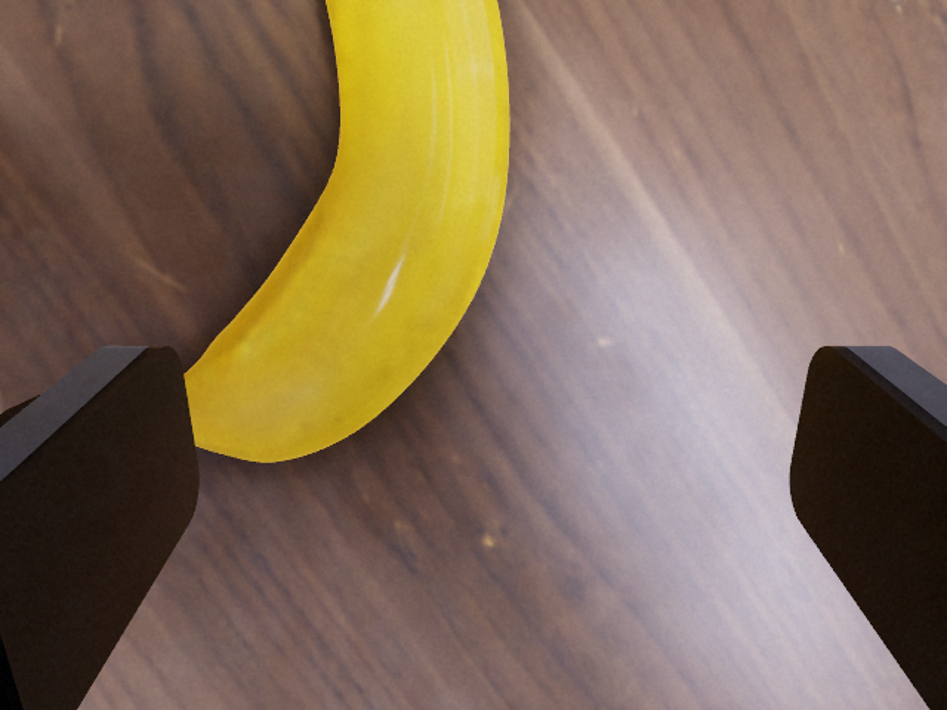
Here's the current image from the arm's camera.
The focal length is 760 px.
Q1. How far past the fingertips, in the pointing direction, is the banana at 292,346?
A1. around 5.8 centimetres

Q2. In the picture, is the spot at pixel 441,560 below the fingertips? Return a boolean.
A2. true

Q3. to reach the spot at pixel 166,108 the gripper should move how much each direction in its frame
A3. left by 7.4 centimetres / up by 2.7 centimetres / forward by 10.5 centimetres

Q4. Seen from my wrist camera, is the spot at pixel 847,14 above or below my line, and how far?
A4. up by 4.8 centimetres

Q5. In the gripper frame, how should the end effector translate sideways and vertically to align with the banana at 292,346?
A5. left by 3.8 centimetres / down by 1.4 centimetres

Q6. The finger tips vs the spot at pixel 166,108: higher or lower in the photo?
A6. lower

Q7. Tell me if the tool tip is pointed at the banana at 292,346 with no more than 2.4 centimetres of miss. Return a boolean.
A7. false

